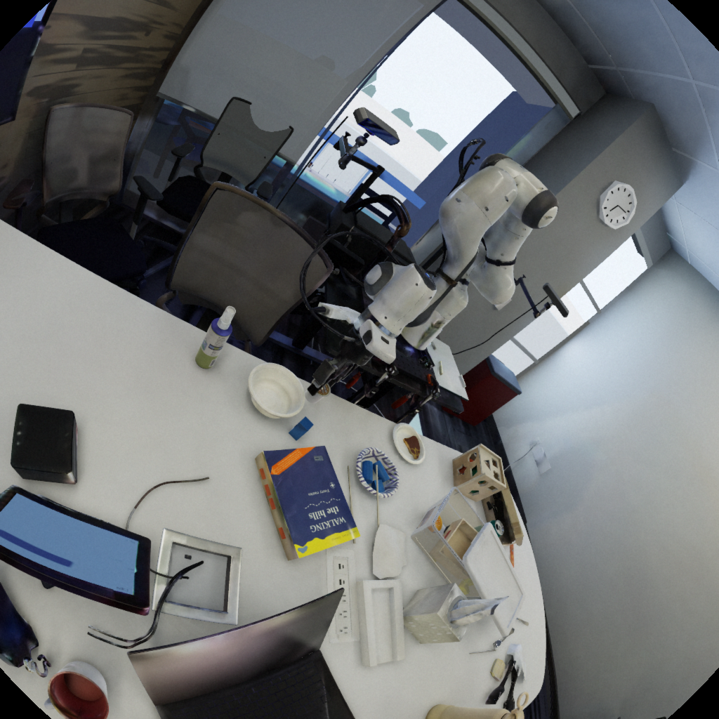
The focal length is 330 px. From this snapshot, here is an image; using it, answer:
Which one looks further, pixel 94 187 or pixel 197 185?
pixel 197 185

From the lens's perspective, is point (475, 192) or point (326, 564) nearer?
point (475, 192)

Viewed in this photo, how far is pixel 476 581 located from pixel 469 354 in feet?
6.081

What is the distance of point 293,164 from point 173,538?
6.526ft

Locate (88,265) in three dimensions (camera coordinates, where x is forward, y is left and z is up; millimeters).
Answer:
(978, 1114, 389)

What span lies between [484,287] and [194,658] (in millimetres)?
1050

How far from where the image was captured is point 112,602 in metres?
0.225

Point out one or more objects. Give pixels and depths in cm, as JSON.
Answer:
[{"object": "blue patterned bowl", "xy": [377, 453], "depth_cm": 90.5}, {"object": "gray tissue box", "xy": [434, 620], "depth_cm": 55.9}, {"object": "black tablet", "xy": [120, 567], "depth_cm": 28.7}, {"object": "chair", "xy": [81, 145], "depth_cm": 84.8}]

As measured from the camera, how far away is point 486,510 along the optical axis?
1101 mm

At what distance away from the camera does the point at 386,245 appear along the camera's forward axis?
41.72 inches

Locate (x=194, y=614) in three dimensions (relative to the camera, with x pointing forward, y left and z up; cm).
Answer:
(39.3, 28.6, -44.4)

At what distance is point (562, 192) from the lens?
1.448 meters

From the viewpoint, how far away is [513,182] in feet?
1.784

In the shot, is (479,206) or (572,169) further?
(572,169)

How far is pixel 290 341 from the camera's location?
2.049 metres

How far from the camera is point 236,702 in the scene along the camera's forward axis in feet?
0.998

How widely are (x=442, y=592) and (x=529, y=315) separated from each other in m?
1.994

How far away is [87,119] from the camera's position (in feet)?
2.570
